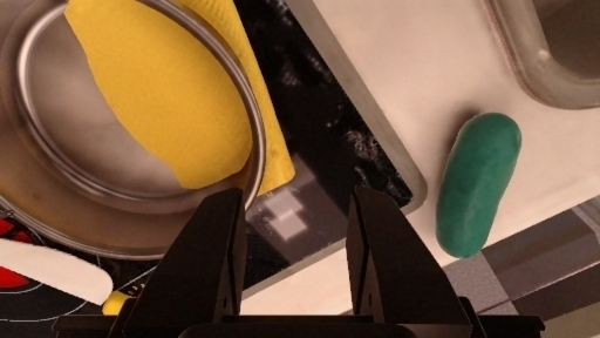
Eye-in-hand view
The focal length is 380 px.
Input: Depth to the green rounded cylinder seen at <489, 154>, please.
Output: Approximately 14.2 centimetres.
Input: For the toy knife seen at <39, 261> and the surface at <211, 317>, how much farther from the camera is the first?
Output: Estimated 11.7 centimetres.
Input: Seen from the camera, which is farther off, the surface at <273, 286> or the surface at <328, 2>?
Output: The surface at <273, 286> is the farther one.
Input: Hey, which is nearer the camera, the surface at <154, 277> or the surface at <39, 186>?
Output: Closer: the surface at <154, 277>
